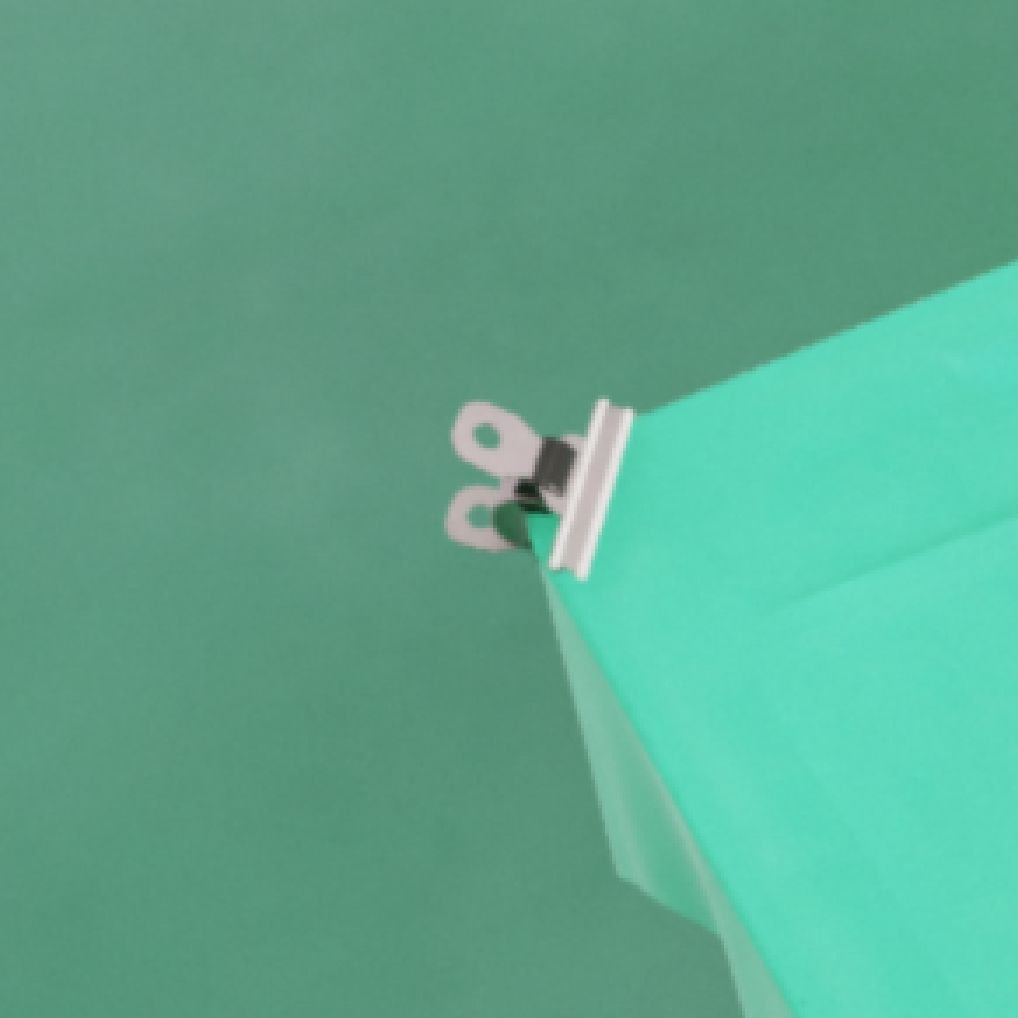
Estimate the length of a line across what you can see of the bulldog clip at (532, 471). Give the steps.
Actual span ≈ 5.8 cm
Opposite edges: (455, 449), (612, 495)
Span in the image = √((612 - 455)² + (495 - 449)²) = 164 px
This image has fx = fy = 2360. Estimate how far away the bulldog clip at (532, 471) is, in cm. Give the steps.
Depth = focal length · actual span / span in the image = 2360 · 5.8 / 164 = 83.5 cm
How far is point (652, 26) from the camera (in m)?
2.137
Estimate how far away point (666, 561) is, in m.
0.806
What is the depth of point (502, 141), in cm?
205.9
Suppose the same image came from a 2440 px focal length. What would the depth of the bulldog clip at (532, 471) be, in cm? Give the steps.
Depth = focal length · actual span / span in the image = 2440 · 5.8 / 164 = 86.3 cm
